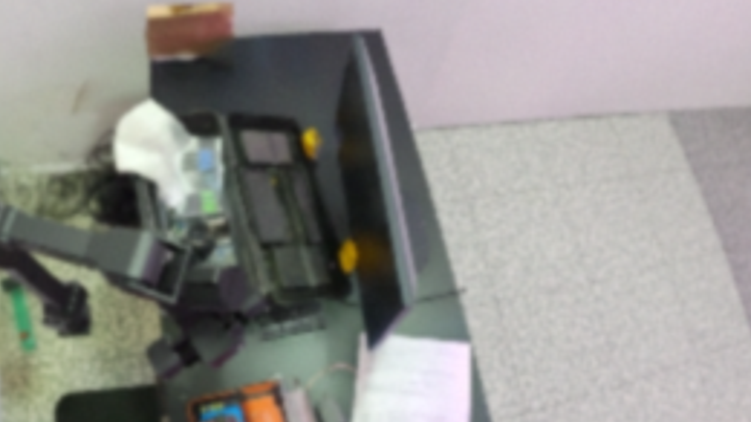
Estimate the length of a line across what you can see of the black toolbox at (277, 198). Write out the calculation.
True span ≈ 40.9 cm
Endpoints: (240, 112), (321, 300)
Span in pixels = √((321 - 240)² + (300 - 112)²) = 205 px
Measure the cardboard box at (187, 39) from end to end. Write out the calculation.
True span ≈ 20.0 cm
Endpoints: (145, 39), (233, 39)
Span in pixels = 233 - 145 = 88 px
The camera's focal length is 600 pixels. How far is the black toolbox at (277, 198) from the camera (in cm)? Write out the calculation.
Distance from the camera = focal length · true span / span in pixels = 600 · 40.9 / 205 = 119.7 cm
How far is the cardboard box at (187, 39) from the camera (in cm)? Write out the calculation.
Distance from the camera = focal length · true span / span in pixels = 600 · 20.0 / 88 = 136.4 cm
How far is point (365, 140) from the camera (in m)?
0.979
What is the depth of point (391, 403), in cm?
104.5
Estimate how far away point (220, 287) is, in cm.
69.8
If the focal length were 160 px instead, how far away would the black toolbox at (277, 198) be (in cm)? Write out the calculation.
Distance from the camera = focal length · true span / span in pixels = 160 · 40.9 / 205 = 31.9 cm
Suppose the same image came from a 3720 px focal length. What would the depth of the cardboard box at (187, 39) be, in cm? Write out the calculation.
Distance from the camera = focal length · true span / span in pixels = 3720 · 20.0 / 88 = 845.5 cm
